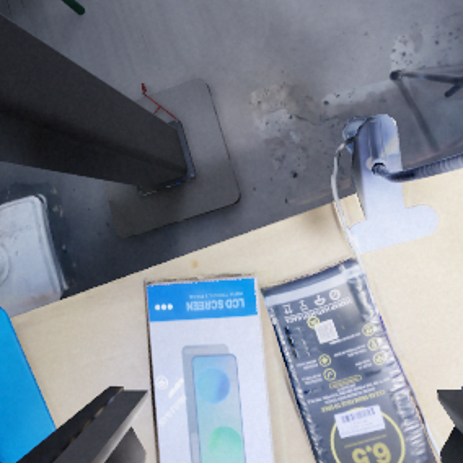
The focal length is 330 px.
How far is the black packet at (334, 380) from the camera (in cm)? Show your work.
Physical span: about 8.7 cm
Edge pixels: (295, 394), (395, 360)
Span in pixels = sqrt((395 - 295)^2 + (394 - 360)^2) = 106 px
Distance = focal length * physical span / span in pixels = 330 * 8.7 / 106 = 27.1 cm
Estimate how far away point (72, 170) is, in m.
0.701
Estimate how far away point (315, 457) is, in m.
0.272
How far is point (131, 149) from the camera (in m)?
0.712
